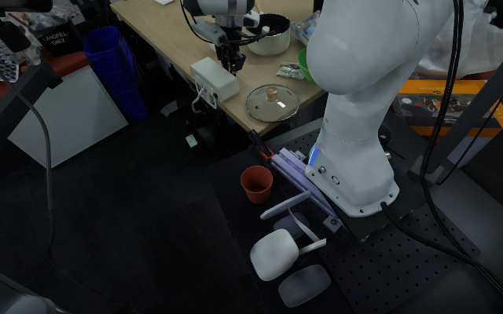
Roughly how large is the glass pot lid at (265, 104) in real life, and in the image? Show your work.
Real size ≈ 17.0 cm
Edge pixels: (245, 104), (300, 104)
Size in pixels = 300 - 245 = 55 px
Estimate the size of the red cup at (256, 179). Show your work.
Real size ≈ 9.6 cm
Edge pixels: (256, 165), (256, 203)
Size in pixels = 203 - 165 = 38 px
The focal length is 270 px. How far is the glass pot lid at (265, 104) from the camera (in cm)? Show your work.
Distance from the camera = focal length * real size / size in pixels = 270 * 17.0 / 55 = 83.5 cm
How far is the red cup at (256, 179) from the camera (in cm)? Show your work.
Distance from the camera = focal length * real size / size in pixels = 270 * 9.6 / 38 = 68.2 cm
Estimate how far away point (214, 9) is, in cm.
64.4
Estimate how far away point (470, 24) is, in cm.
96.3
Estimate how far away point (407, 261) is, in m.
0.56
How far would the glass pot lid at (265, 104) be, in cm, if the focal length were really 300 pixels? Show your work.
Distance from the camera = focal length * real size / size in pixels = 300 * 17.0 / 55 = 92.7 cm
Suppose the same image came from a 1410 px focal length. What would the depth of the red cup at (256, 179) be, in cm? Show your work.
Distance from the camera = focal length * real size / size in pixels = 1410 * 9.6 / 38 = 356.2 cm
